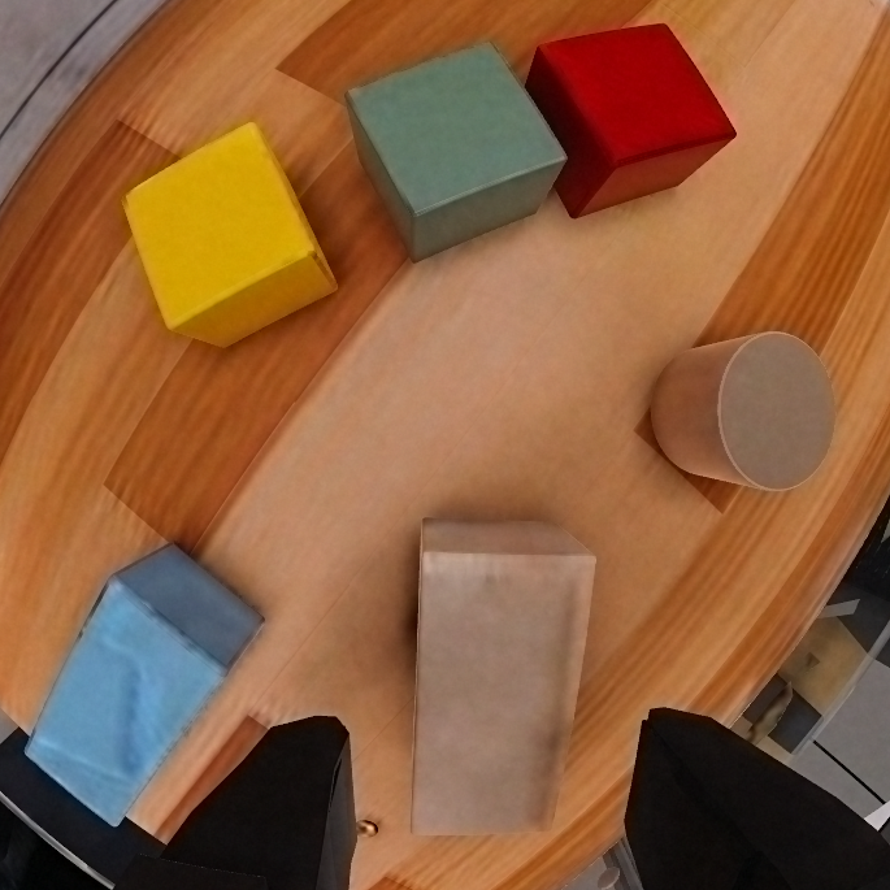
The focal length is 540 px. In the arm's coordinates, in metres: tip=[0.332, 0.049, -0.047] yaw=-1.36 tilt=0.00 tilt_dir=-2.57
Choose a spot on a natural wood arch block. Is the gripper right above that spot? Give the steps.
Natural wood arch block: pixel (525, 603)
Where the gripper would land: (487, 735)
Offset right in the picture ≈ 0.006 m
Offset up in the picture ≈ 0.026 m
Picture right, in the arm's axes = (cos(yaw), sin(yaw)) = (cos(-1.36), sin(-1.36)) = (0.209, -0.978)
Picture up, in the arm's axes = (-sin(yaw), cos(yaw)) = (0.978, 0.209)
Move = offset right × picture right + offset up × picture up = 0.006 × (0.209, -0.978) + 0.026 × (0.978, 0.209) = (0.027, 0.000) m
Target = tip + move = (0.332, 0.049) + (0.027, 0.000) = (0.359, 0.049) m
Length of the move = √(0.027² + 0.000²) = 0.027 m
Lined up (within 0.02 m)? 0.027 ≥ 0.02, so no
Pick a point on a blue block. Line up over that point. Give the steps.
Blue block: pixel (152, 680)
Where the gripper would land: (487, 735)
Offset right in the picture ≈ -0.063 m
Offset up in the picture ≈ 0.008 m
Picture right, in the arm's axes = (cos(yaw), sin(yaw)) = (cos(-1.36), sin(-1.36)) = (0.209, -0.978)
Picture up, in the arm's axes = (-sin(yaw), cos(yaw)) = (0.978, 0.209)
Move = offset right × picture right + offset up × picture up = -0.063 × (0.209, -0.978) + 0.008 × (0.978, 0.209) = (-0.005, 0.063) m
Target = tip + move = (0.332, 0.049) + (-0.005, 0.063) = (0.327, 0.112) m
Length of the move = √((-0.005)² + 0.063²) = 0.063 m
Lined up already (within 0.02 m)? 0.063 ≥ 0.02, so no
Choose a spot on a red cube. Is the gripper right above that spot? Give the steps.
Red cube: pixel (643, 142)
Where the gripper would land: (487, 735)
Offset right in the picture ≈ 0.027 m
Offset up in the picture ≈ 0.107 m
Picture right, in the arm's axes = (cos(yaw), sin(yaw)) = (cos(-1.36), sin(-1.36)) = (0.209, -0.978)
Picture up, in the arm's axes = (-sin(yaw), cos(yaw)) = (0.978, 0.209)
Move = offset right × picture right + offset up × picture up = 0.027 × (0.209, -0.978) + 0.107 × (0.978, 0.209) = (0.110, -0.004) m
Target = tip + move = (0.332, 0.049) + (0.110, -0.004) = (0.442, 0.045) m
Length of the move = √(0.110² + (-0.004)²) = 0.110 m
Lined up (within 0.02 m)? 0.110 ≥ 0.02, so no
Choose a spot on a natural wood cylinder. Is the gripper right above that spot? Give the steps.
Natural wood cylinder: pixel (767, 404)
Where the gripper would land: (487, 735)
Offset right in the picture ≈ 0.050 m
Offset up in the picture ≈ 0.060 m
Picture right, in the arm's axes = (cos(yaw), sin(yaw)) = (cos(-1.36), sin(-1.36)) = (0.209, -0.978)
Picture up, in the arm's axes = (-sin(yaw), cos(yaw)) = (0.978, 0.209)
Move = offset right × picture right + offset up × picture up = 0.050 × (0.209, -0.978) + 0.060 × (0.978, 0.209) = (0.069, -0.036) m
Target = tip + move = (0.332, 0.049) + (0.069, -0.036) = (0.401, 0.013) m
Length of the move = √(0.069² + (-0.036)²) = 0.078 m
Lined up (within 0.02 m)? 0.078 ≥ 0.02, so no
